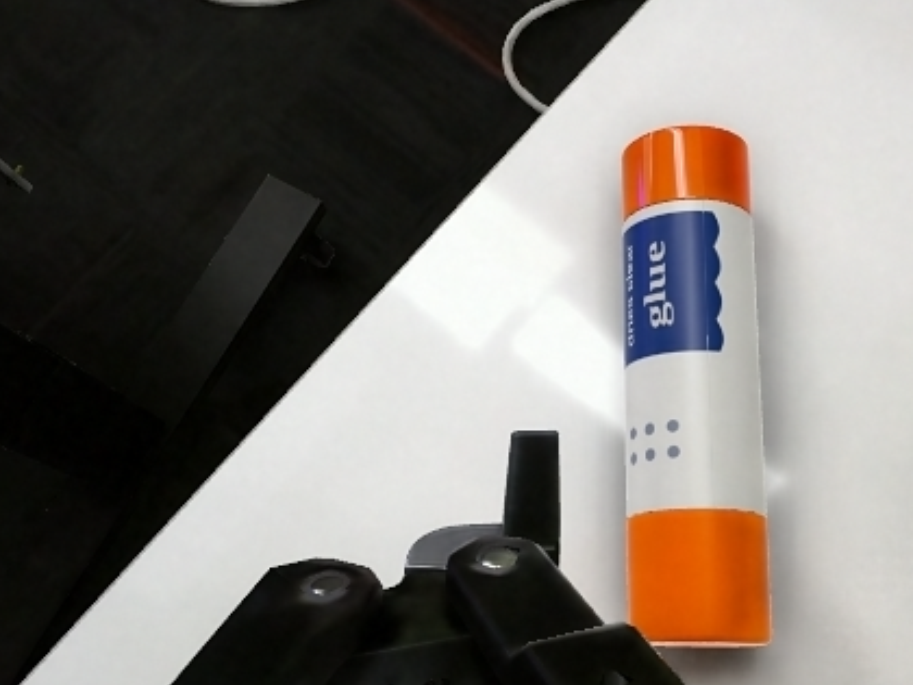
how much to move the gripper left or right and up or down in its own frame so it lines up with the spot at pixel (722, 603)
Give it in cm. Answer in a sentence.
You'd move 0.3 cm right and 3.3 cm down.
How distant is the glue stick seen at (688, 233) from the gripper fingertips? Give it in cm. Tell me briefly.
My estimate: 6.5 cm.
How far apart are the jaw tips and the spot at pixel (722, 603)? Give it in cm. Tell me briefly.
3.8 cm from the fingertips.
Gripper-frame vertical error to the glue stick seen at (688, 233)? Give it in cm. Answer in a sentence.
Go 2.5 cm up.
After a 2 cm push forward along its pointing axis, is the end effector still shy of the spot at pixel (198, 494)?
yes
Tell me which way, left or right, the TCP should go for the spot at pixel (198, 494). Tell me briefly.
The spot at pixel (198, 494)? left.
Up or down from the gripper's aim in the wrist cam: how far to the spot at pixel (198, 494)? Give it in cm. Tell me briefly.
Estimate: 3.2 cm down.
